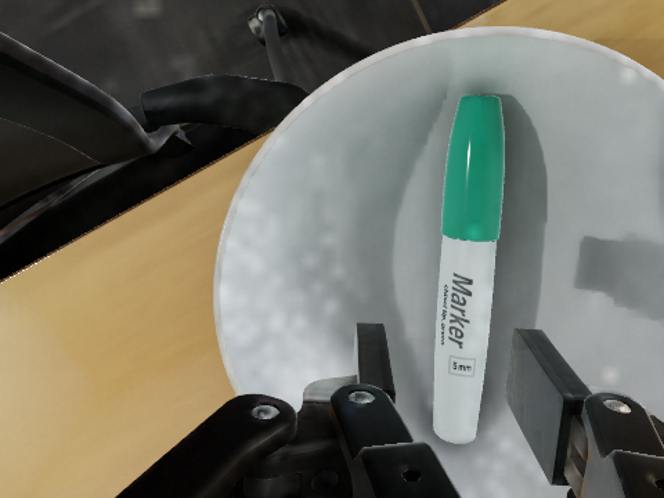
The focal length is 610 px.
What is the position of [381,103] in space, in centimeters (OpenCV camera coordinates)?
(1.8, -5.4, 22.8)

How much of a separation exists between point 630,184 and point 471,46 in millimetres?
90

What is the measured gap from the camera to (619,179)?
234 mm

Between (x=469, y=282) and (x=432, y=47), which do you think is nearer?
(x=432, y=47)

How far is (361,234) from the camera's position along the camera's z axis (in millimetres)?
263

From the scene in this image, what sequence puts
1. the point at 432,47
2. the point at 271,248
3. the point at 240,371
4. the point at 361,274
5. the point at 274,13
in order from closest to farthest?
the point at 432,47 < the point at 240,371 < the point at 271,248 < the point at 361,274 < the point at 274,13

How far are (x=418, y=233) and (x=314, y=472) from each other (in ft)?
0.531

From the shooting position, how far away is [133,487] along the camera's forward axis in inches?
3.61

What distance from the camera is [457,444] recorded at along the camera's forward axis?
257 mm

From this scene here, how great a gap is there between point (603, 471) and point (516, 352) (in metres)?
0.060

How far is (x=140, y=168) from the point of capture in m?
0.606

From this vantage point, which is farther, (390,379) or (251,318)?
(251,318)

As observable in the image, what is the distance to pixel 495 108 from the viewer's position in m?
0.220

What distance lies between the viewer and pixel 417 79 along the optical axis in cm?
21.8

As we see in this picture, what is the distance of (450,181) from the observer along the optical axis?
23.0 centimetres

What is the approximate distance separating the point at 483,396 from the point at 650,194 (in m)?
0.109

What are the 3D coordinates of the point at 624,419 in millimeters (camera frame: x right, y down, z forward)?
(55, 32, 114)
